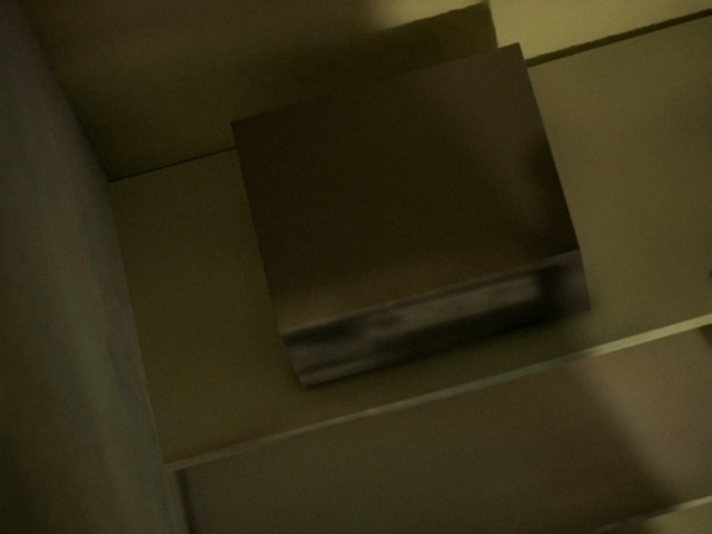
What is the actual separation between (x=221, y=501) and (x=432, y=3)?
0.480m

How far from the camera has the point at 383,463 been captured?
234.4cm

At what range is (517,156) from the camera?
2.225 m

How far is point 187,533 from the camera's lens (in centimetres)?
231.9

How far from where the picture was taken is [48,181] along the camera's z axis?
2.066 meters

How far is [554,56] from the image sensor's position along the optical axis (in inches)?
94.99

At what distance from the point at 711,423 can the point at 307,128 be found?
44.0 cm

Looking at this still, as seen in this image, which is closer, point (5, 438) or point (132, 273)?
point (5, 438)

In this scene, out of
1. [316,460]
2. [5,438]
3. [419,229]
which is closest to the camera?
[5,438]

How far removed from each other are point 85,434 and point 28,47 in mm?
395

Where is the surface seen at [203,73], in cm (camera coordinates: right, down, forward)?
(-13.5, -17.0, 231.6)

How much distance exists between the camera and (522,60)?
2.266 meters

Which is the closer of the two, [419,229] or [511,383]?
[419,229]

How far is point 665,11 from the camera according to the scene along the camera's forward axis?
2.388 metres

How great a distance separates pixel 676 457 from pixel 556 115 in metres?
0.327

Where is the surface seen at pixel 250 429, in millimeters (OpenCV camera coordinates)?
(-91, 141, 2281)

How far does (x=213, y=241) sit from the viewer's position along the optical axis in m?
2.370
